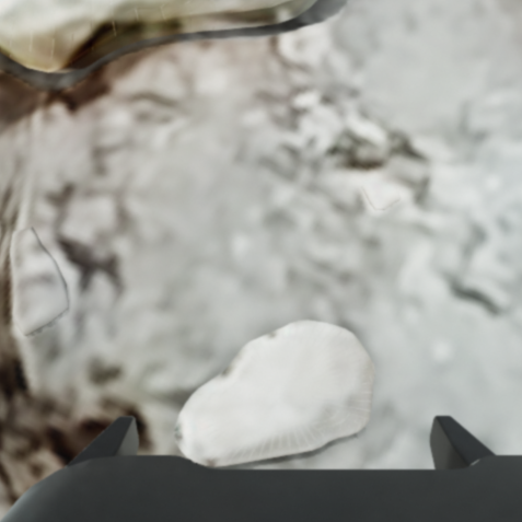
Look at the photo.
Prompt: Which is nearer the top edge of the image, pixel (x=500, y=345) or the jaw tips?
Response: Pixel (x=500, y=345)

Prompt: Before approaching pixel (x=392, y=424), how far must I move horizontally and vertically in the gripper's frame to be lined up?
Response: Right by 4.2 centimeters; down by 3.4 centimeters

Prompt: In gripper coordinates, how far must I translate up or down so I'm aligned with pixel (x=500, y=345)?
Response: Down by 1.1 centimeters

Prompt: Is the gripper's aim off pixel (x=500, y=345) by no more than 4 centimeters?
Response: No

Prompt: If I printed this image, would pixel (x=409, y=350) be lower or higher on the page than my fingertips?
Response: Higher

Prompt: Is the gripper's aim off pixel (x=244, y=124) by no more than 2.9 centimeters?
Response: No

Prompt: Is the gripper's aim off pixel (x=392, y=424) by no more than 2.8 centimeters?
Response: No

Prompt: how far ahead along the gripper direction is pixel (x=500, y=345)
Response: About 5.8 centimeters

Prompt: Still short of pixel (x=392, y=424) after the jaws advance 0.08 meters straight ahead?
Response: No

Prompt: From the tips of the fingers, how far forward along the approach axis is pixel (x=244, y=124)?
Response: About 13.0 centimeters

